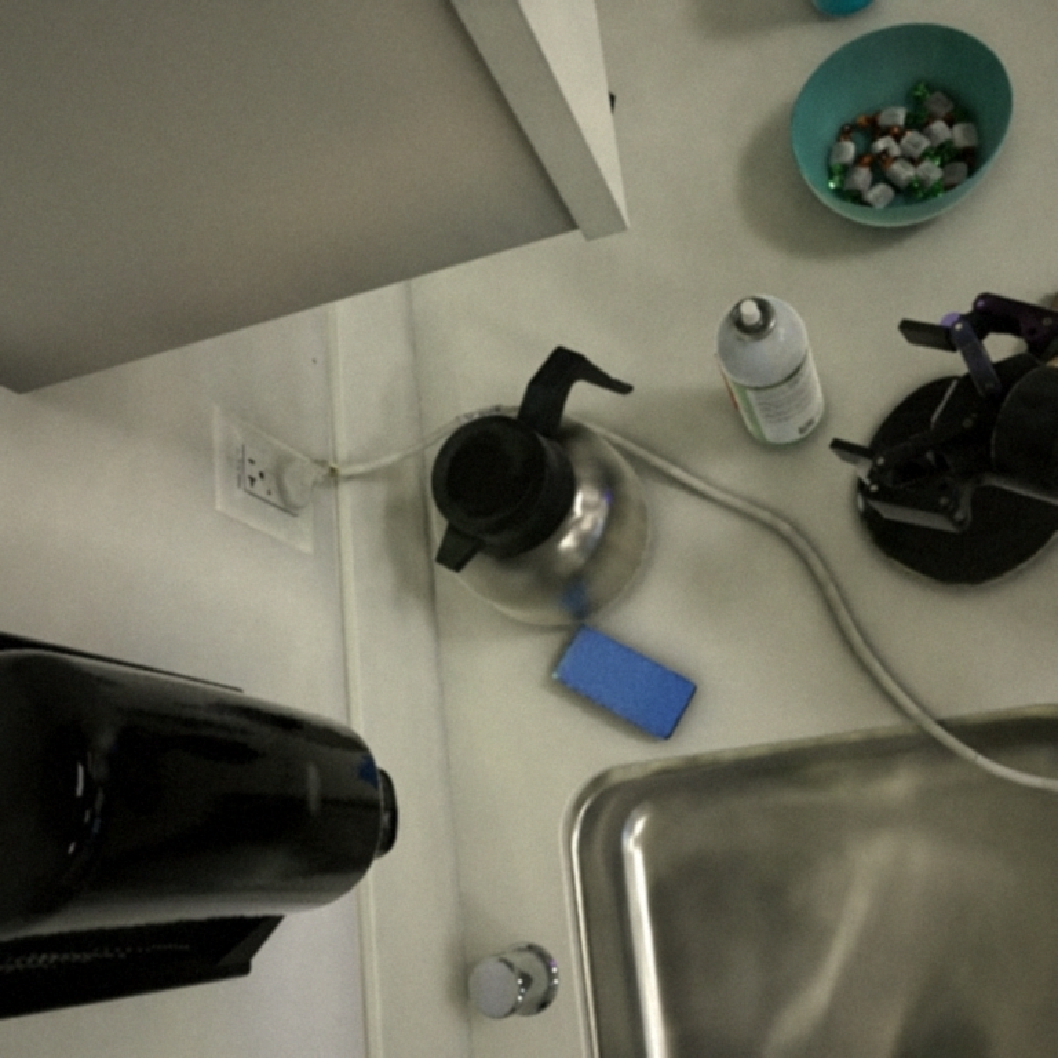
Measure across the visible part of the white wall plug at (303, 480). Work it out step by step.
Actual size ≈ 3.3 cm
Edges: (303, 464), (303, 508)
Size in the image = 508 - 464 = 44 px
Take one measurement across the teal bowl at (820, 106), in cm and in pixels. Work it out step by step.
Actual size ≈ 17.8 cm
Edges: (823, 201), (981, 42)
Size in the image = √((981 - 823)² + (201 - 42)²) = 224 px
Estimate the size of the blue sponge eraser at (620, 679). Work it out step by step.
Actual size ≈ 10.8 cm
Edges: (566, 649), (683, 714)
Size in the image = √((683 - 566)² + (714 - 649)²) = 134 px
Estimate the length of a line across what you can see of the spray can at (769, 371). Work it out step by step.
Actual size ≈ 6.5 cm
Edges: (727, 386), (812, 357)
Size in the image = √((812 - 727)² + (386 - 357)²) = 90 px
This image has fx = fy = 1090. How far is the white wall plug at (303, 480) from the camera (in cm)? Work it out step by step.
Distance = focal length × actual size / size in the image = 1090 × 3.3 / 44 = 81.8 cm
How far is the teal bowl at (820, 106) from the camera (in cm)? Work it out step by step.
Distance = focal length × actual size / size in the image = 1090 × 17.8 / 224 = 86.6 cm
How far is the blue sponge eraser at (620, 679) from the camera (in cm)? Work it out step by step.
Distance = focal length × actual size / size in the image = 1090 × 10.8 / 134 = 87.9 cm
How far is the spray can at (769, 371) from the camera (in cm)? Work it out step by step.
Distance = focal length × actual size / size in the image = 1090 × 6.5 / 90 = 78.7 cm
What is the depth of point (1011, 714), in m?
0.808
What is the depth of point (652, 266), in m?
0.991
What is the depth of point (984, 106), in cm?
89.8
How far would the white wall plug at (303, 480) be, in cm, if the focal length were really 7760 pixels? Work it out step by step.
Distance = focal length × actual size / size in the image = 7760 × 3.3 / 44 = 582.0 cm
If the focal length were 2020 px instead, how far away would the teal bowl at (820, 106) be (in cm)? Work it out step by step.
Distance = focal length × actual size / size in the image = 2020 × 17.8 / 224 = 160.5 cm
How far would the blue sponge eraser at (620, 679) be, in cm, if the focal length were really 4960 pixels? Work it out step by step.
Distance = focal length × actual size / size in the image = 4960 × 10.8 / 134 = 399.8 cm
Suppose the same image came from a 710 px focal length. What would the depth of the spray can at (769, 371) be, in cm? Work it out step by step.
Distance = focal length × actual size / size in the image = 710 × 6.5 / 90 = 51.3 cm
